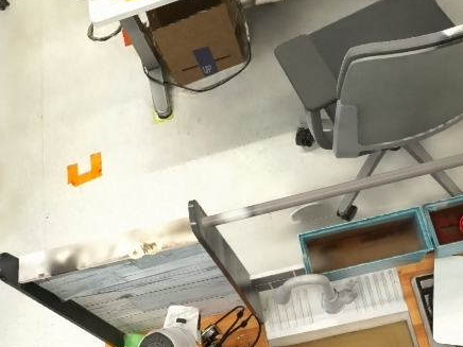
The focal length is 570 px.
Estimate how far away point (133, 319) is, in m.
1.314
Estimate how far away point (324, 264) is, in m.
1.251
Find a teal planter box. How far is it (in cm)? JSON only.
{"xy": [401, 230], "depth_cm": 124.1}
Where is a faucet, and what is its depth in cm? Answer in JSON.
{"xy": [325, 284], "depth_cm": 115.0}
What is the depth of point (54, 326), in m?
2.096
